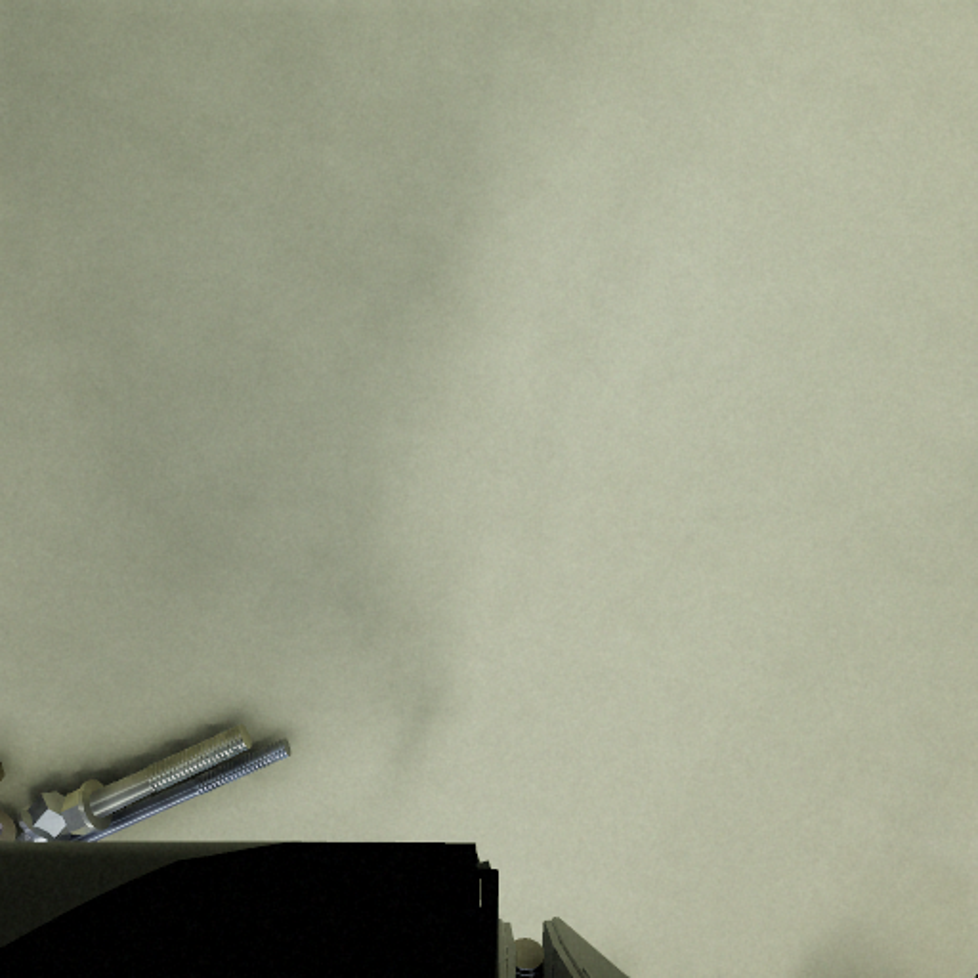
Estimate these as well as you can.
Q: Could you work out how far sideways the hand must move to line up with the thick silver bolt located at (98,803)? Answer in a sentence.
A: That's 9.0 centimetres to the left.
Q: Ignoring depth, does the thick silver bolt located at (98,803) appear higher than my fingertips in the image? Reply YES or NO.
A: YES.
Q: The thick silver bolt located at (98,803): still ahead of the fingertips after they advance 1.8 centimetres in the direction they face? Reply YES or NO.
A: YES
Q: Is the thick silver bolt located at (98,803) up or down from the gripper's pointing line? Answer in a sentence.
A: It's down in the gripper's frame.
